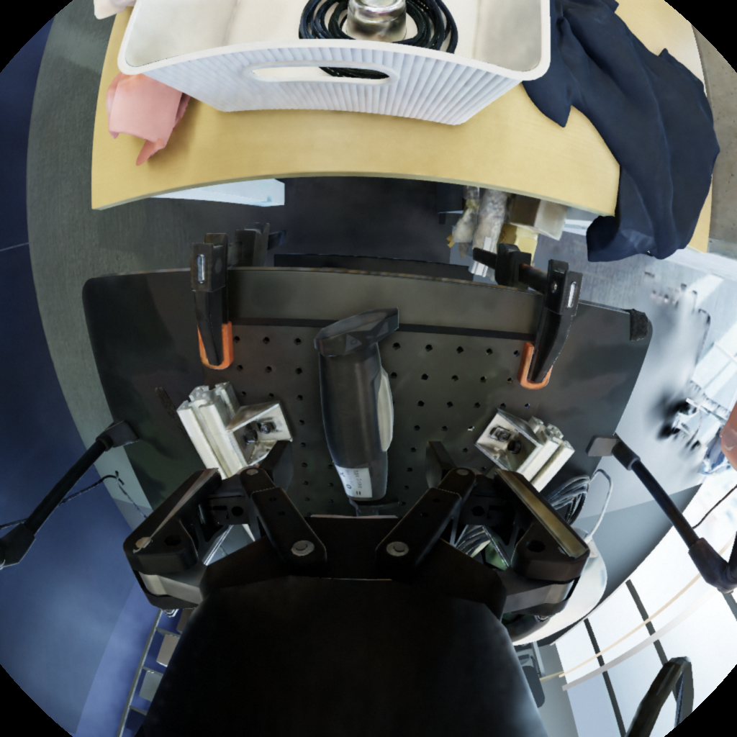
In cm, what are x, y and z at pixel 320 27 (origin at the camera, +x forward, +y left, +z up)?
(19.5, 4.8, 34.3)

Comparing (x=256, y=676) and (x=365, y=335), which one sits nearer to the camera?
(x=256, y=676)

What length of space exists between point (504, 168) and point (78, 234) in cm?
168.1

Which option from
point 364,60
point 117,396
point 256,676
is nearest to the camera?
point 256,676

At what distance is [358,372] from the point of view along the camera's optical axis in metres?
0.22

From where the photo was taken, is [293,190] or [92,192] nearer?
[92,192]

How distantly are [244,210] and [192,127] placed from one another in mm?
836

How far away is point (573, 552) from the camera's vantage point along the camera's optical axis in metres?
0.07

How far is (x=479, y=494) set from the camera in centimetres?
11.7

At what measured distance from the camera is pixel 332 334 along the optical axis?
0.688 ft

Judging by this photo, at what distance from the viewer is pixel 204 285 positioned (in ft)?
0.64

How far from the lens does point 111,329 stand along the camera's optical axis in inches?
10.03

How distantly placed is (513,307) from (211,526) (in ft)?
0.84

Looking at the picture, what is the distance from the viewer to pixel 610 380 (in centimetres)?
27.7

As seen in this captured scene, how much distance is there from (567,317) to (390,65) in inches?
8.31

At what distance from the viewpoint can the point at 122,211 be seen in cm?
96.1

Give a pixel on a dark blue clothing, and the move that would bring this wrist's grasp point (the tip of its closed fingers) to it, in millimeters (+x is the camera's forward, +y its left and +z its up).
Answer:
(676, 185), offset (73, -431, 300)

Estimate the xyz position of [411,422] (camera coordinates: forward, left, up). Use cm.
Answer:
(27.9, -3.7, -4.7)
